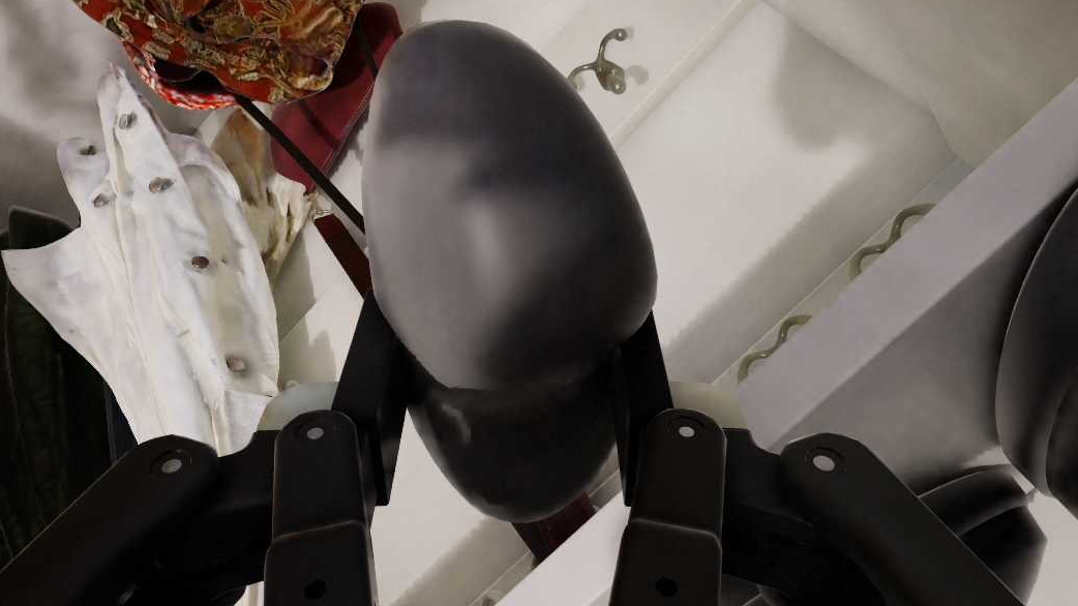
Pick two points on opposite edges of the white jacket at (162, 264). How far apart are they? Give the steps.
Physical span ≈ 23.8 cm
Edge pixels: (65, 341), (242, 201)
Span in the image = √((242 - 65)² + (341 - 201)²) = 226 px
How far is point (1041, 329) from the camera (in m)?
0.203
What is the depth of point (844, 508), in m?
0.103
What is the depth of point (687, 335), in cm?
56.9
